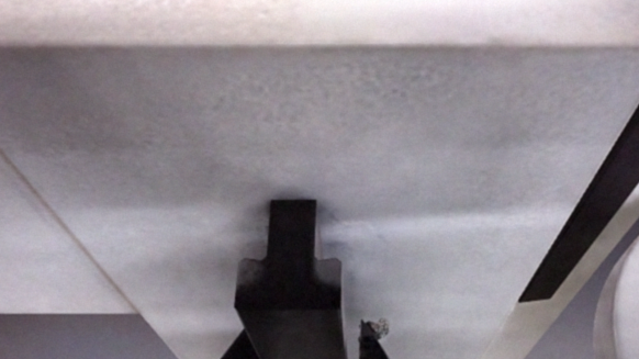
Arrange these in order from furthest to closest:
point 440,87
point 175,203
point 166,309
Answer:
point 166,309 → point 175,203 → point 440,87

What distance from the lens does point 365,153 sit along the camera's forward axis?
7.0cm

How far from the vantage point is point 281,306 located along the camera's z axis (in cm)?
7.2

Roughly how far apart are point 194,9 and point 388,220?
1.52 inches

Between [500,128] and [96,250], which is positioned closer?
[500,128]

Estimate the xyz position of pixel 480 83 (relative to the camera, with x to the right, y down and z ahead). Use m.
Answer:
(0.015, -0.009, 0.059)

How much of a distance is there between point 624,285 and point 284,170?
12.4cm

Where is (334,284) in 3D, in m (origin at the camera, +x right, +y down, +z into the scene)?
(0.002, 0.012, 0.073)

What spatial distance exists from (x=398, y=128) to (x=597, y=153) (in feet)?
0.076

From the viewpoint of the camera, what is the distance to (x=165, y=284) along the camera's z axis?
105 millimetres

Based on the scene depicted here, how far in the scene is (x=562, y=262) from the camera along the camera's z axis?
0.195 m

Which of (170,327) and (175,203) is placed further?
(170,327)

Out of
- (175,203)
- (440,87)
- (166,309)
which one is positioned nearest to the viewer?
(440,87)

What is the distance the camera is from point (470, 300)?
10.8cm

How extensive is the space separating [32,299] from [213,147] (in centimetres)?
6.1

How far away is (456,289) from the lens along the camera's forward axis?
0.104 metres

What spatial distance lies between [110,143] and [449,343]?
0.282 feet

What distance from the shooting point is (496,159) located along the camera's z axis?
0.070m

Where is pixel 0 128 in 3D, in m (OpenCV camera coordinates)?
(-0.034, -0.005, 0.068)

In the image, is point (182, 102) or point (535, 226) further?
point (535, 226)

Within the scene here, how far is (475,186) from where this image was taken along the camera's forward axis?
0.247 feet

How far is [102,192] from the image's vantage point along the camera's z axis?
0.260 feet
